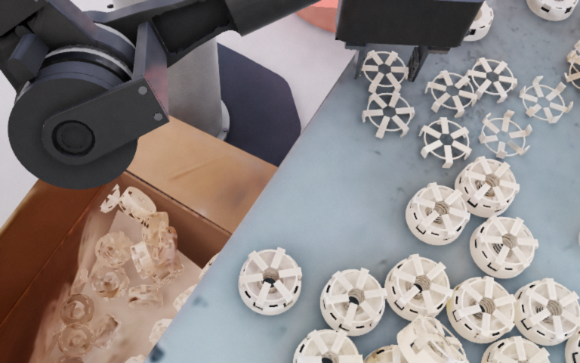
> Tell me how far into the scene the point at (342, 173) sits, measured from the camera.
67.8 cm
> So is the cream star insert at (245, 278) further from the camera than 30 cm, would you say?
yes
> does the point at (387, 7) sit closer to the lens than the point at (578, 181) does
yes
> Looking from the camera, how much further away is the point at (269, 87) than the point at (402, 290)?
89.4 cm
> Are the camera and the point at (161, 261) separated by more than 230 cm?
no
